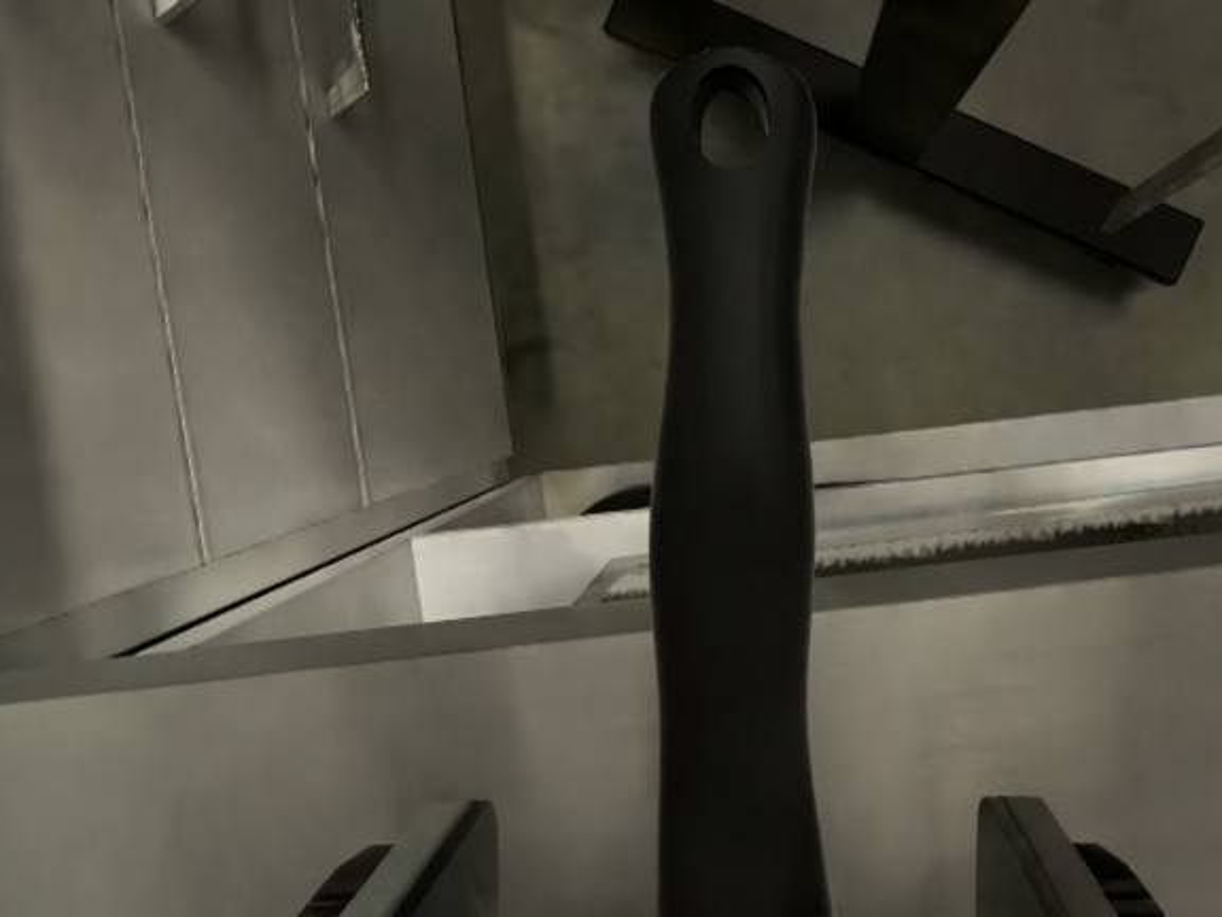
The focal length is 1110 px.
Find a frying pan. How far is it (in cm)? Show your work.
Location: (747, 408)
Endpoints: (651, 484), (814, 481)
Span in the image = √((814 - 651)² + (484 - 481)²) = 163 px
True span ≈ 2.4 cm
Depth = focal length · true span / span in the image = 1110 · 2.4 / 163 = 16.3 cm
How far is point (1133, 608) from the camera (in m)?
0.251
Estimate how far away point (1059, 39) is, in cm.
113.9
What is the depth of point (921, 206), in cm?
115.4
